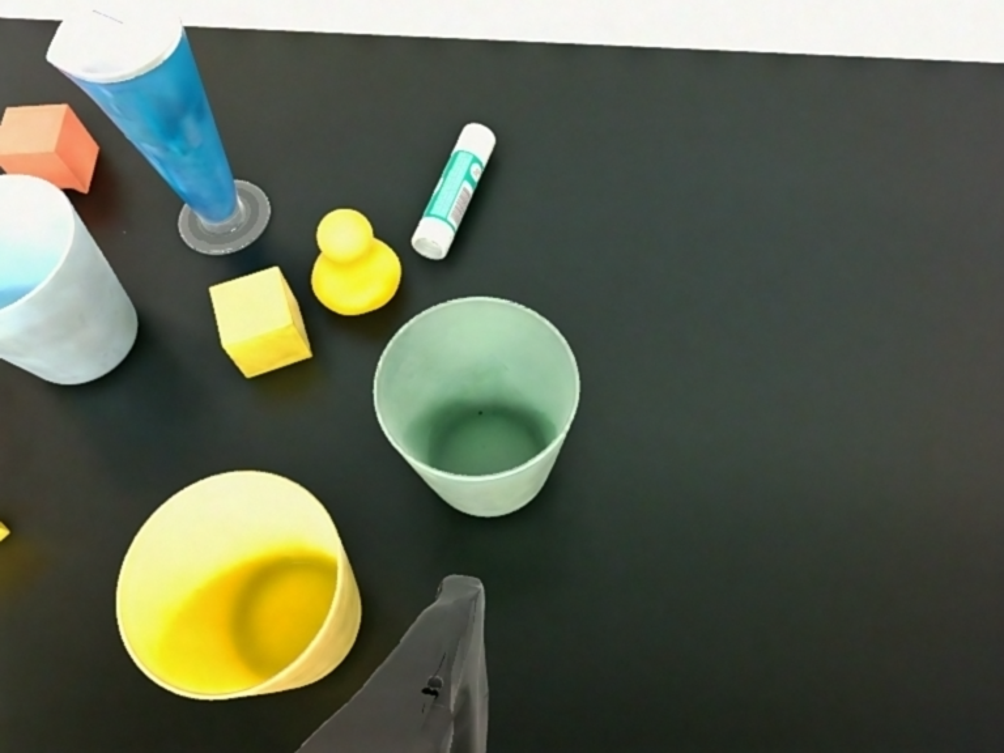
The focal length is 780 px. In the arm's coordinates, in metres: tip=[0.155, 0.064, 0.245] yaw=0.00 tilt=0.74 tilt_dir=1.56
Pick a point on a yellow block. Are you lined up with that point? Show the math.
Yellow block: pixel (252, 307)
Spot straight below the gripper: (653, 711)
Offset right in the picture ≈ -0.174 m
Offset up in the picture ≈ 0.176 m
Picture right, in the arm's axes = (cos(yaw), sin(yaw)) = (cos(0.00), sin(0.00)) = (1.000, 0.000)
Picture up, in the arm's axes = (-sin(yaw), cos(yaw)) = (0.000, 1.000)
Move = offset right × picture right + offset up × picture up = -0.174 × (1.000, 0.000) + 0.176 × (0.000, 1.000) = (-0.174, 0.176) m
Target = tip + move = (0.155, 0.064) + (-0.174, 0.176) = (-0.019, 0.240) m
Length of the move = √((-0.174)² + 0.176²) = 0.247 m
Lined up (within 0.02 m)? 0.247 ≥ 0.02, so no
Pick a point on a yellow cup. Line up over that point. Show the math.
Yellow cup: pixel (252, 590)
Spot straight below the gripper: (653, 711)
Offset right in the picture ≈ -0.168 m
Offset up in the picture ≈ 0.051 m
Picture right, in the arm's axes = (cos(yaw), sin(yaw)) = (cos(0.00), sin(0.00)) = (1.000, 0.000)
Picture up, in the arm's axes = (-sin(yaw), cos(yaw)) = (0.000, 1.000)
Move = offset right × picture right + offset up × picture up = -0.168 × (1.000, 0.000) + 0.051 × (0.000, 1.000) = (-0.168, 0.051) m
Target = tip + move = (0.155, 0.064) + (-0.168, 0.051) = (-0.013, 0.115) m
Length of the move = √((-0.168)² + 0.051²) = 0.176 m
Lined up before the move (within 0.02 m)? 0.176 ≥ 0.02, so no
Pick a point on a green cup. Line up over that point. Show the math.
Green cup: pixel (477, 379)
Spot straight below the gripper: (653, 711)
Offset right in the picture ≈ -0.068 m
Offset up in the picture ≈ 0.138 m
Picture right, in the arm's axes = (cos(yaw), sin(yaw)) = (cos(0.00), sin(0.00)) = (1.000, 0.000)
Picture up, in the arm's axes = (-sin(yaw), cos(yaw)) = (0.000, 1.000)
Move = offset right × picture right + offset up × picture up = -0.068 × (1.000, 0.000) + 0.138 × (0.000, 1.000) = (-0.068, 0.138) m
Target = tip + move = (0.155, 0.064) + (-0.068, 0.138) = (0.087, 0.202) m
Length of the move = √((-0.068)² + 0.138²) = 0.154 m
Lined up before the move (within 0.02 m)? 0.154 ≥ 0.02, so no
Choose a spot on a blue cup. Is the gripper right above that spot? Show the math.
Blue cup: pixel (143, 96)
Spot straight below the gripper: (653, 711)
Offset right in the picture ≈ -0.203 m
Offset up in the picture ≈ 0.236 m
Picture right, in the arm's axes = (cos(yaw), sin(yaw)) = (cos(0.00), sin(0.00)) = (1.000, 0.000)
Picture up, in the arm's axes = (-sin(yaw), cos(yaw)) = (0.000, 1.000)
Move = offset right × picture right + offset up × picture up = -0.203 × (1.000, 0.000) + 0.236 × (0.000, 1.000) = (-0.203, 0.236) m
Target = tip + move = (0.155, 0.064) + (-0.203, 0.236) = (-0.048, 0.300) m
Length of the move = √((-0.203)² + 0.236²) = 0.311 m
Lined up (within 0.02 m)? 0.311 ≥ 0.02, so no
